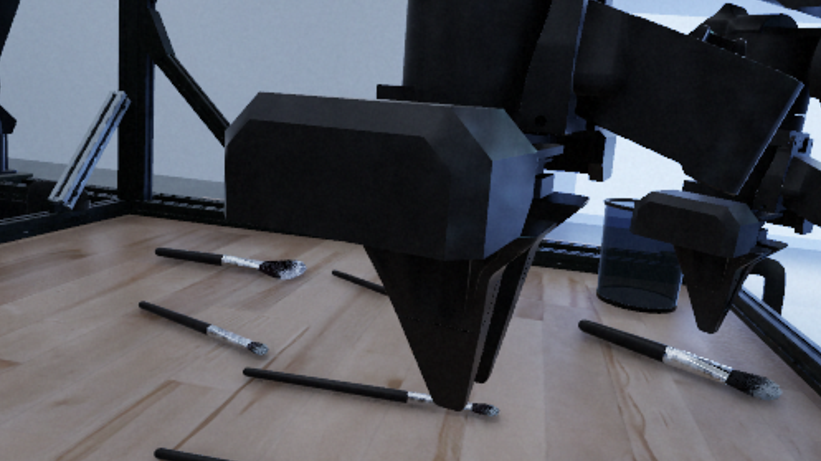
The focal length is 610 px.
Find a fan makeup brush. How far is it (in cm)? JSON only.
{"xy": [271, 270], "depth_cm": 58.6}
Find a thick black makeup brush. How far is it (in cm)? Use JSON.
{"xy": [664, 352], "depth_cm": 45.1}
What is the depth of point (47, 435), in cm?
29.6
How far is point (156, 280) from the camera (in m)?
0.549
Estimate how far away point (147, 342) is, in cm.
41.3
